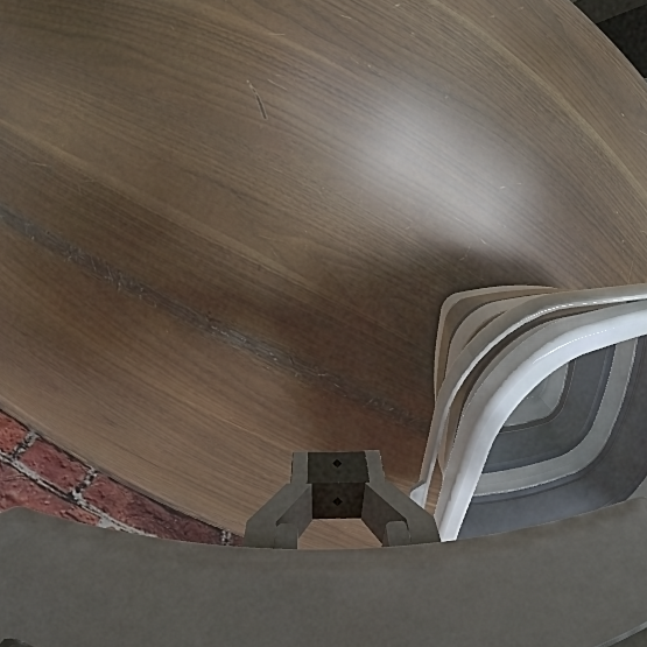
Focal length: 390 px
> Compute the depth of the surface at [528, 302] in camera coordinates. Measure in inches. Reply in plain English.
About 6in from the camera.
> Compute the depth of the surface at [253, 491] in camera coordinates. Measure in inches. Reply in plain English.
About 17in from the camera.
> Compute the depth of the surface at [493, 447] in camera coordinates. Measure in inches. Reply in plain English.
About 14in from the camera.
